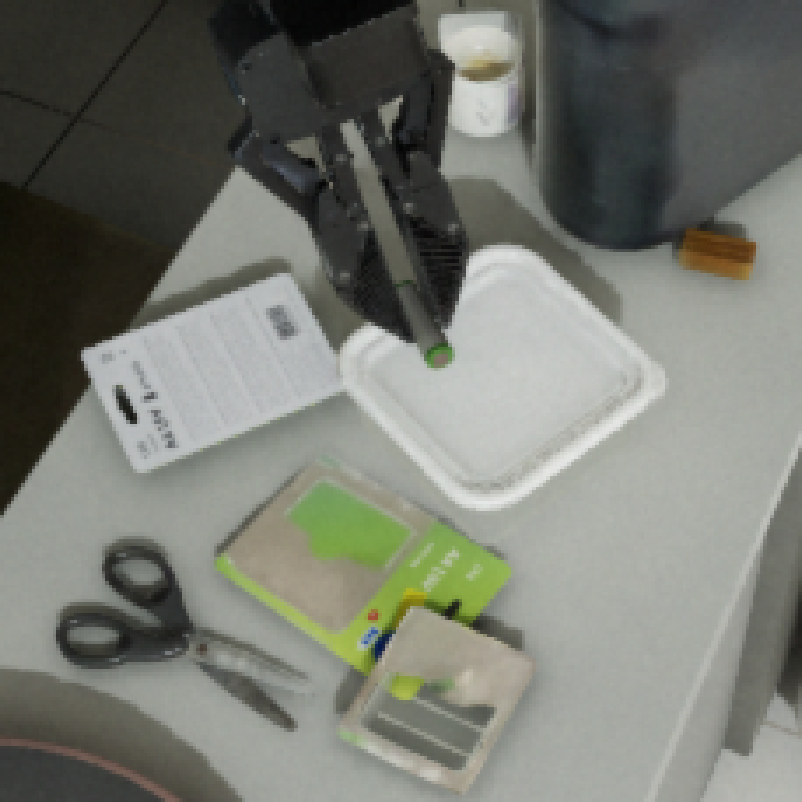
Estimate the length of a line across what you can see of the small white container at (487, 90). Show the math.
True size ≈ 7.2 cm
Opposite edges: (477, 7), (493, 136)
Size in pixels = sqrt((493 - 477)^2 + (136 - 7)^2) = 130 px
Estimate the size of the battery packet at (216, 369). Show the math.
True size ≈ 11.5 cm
Opposite edges: (108, 413), (319, 329)
Size in pixels = sqrt((319 - 108)^2 + (413 - 329)^2) = 227 px
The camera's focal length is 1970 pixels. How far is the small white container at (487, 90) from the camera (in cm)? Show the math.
Distance = focal length * true size / size in pixels = 1970 * 7.2 / 130 = 109.1 cm
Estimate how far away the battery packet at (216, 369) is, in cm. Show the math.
Distance = focal length * true size / size in pixels = 1970 * 11.5 / 227 = 99.8 cm
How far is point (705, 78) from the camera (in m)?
0.962
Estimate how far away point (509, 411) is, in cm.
94.0
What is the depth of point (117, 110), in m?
2.522
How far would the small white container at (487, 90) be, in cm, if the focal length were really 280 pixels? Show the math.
Distance = focal length * true size / size in pixels = 280 * 7.2 / 130 = 15.5 cm
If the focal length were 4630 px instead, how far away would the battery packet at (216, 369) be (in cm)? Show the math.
Distance = focal length * true size / size in pixels = 4630 * 11.5 / 227 = 234.6 cm
